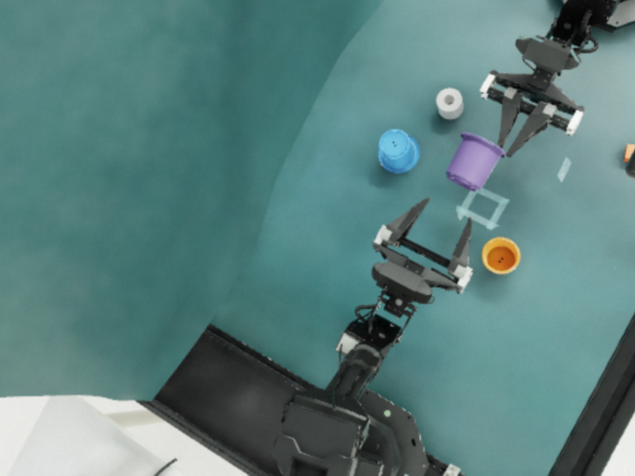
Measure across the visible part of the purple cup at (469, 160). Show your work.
Physical size ≈ 6.1 cm
Opposite edges: (455, 153), (491, 172)
Size in the image = √((491 - 455)² + (172 - 153)²) = 41 px
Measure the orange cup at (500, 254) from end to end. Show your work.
Physical size ≈ 6.0 cm
Opposite edges: (484, 263), (518, 246)
Size in the image = √((518 - 484)² + (263 - 246)²) = 38 px
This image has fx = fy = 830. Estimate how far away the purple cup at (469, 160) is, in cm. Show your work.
Distance from the camera = focal length · physical size / size in the image = 830 · 6.1 / 41 = 123.5 cm
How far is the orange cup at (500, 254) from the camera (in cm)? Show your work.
Distance from the camera = focal length · physical size / size in the image = 830 · 6.0 / 38 = 131.1 cm
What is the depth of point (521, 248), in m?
1.412
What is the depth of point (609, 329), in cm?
134.5
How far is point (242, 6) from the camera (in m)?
1.244
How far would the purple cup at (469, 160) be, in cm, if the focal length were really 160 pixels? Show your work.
Distance from the camera = focal length · physical size / size in the image = 160 · 6.1 / 41 = 23.8 cm
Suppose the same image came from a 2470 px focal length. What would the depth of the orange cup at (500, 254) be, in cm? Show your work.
Distance from the camera = focal length · physical size / size in the image = 2470 · 6.0 / 38 = 390.0 cm
